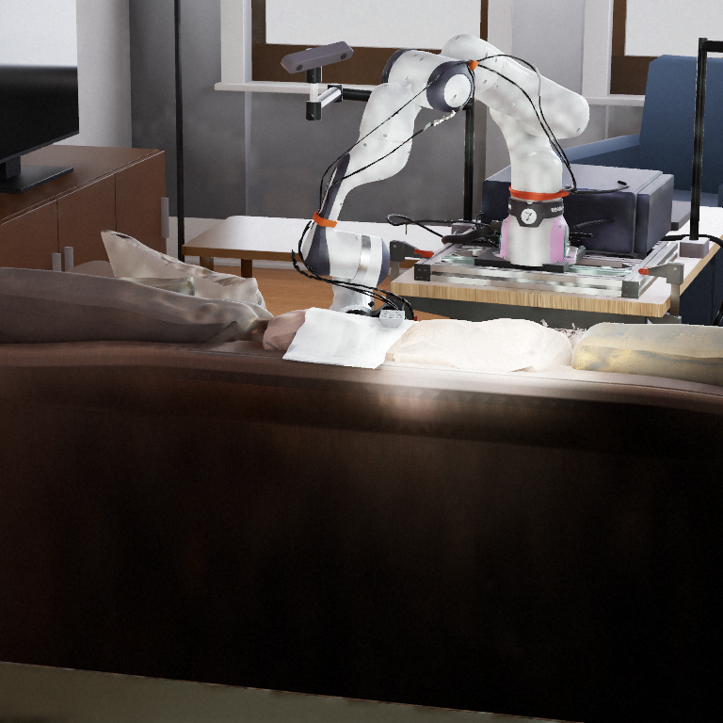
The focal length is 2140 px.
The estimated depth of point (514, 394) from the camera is 3.67 m.
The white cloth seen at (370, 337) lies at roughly 3.79 m from the camera.
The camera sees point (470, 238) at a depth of 4.88 m.
